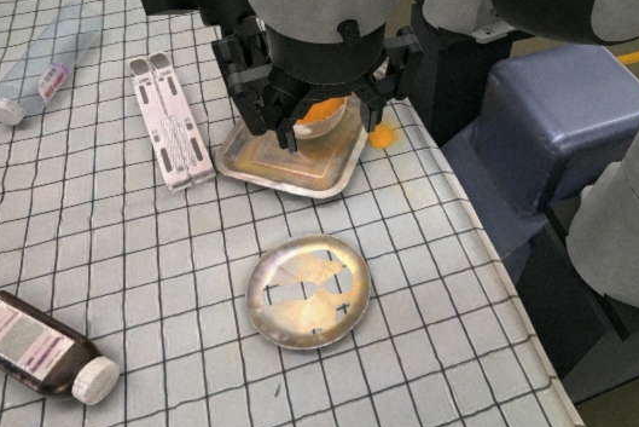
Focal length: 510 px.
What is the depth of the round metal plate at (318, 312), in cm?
57.1
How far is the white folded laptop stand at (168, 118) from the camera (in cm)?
68.7
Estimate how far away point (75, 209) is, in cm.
64.3
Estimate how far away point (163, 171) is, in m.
0.660
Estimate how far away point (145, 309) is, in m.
0.557
